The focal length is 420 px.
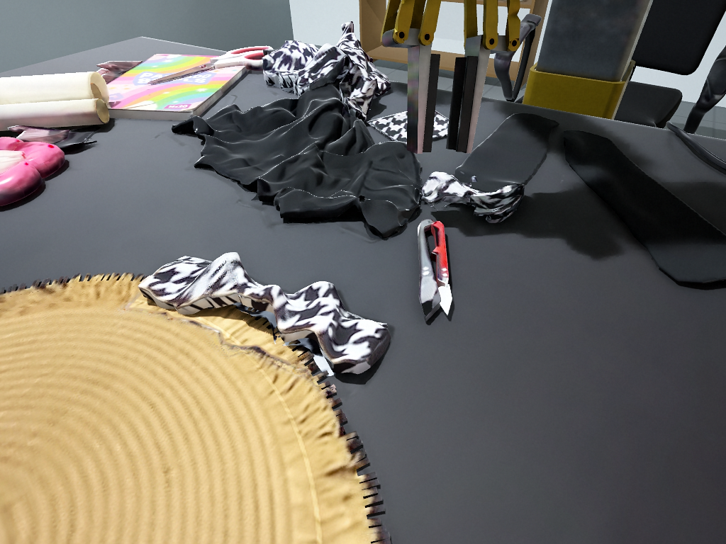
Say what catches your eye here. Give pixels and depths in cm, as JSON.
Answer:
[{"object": "crumpled houndstooth garment", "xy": [347, 64], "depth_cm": 53.2}, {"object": "houndstooth headband", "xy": [205, 289], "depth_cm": 26.9}, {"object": "cream paper roll", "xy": [15, 101], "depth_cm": 49.1}, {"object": "crumpled black garment", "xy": [279, 165], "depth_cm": 39.2}, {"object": "black cloth", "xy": [496, 161], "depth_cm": 41.4}]

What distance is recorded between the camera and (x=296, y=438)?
0.206 metres

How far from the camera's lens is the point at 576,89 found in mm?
736

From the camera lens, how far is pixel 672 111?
132.5 cm

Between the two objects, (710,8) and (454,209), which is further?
(710,8)

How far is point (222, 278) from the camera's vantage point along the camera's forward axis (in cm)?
26.8

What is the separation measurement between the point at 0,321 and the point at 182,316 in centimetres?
11.7

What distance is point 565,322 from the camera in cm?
26.2

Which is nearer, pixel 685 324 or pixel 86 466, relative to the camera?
pixel 86 466

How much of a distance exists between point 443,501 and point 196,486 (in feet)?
0.367

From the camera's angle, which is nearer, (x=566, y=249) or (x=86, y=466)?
(x=86, y=466)

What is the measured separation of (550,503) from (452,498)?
43mm

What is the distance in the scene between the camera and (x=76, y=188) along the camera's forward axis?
399 millimetres

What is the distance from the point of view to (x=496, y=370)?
9.33 inches

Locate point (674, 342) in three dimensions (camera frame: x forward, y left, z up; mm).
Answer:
(249, -186, -42)

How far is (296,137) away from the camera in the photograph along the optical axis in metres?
0.449

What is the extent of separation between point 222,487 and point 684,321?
0.926 ft

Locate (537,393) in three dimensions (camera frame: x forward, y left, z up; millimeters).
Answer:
(225, -94, -66)
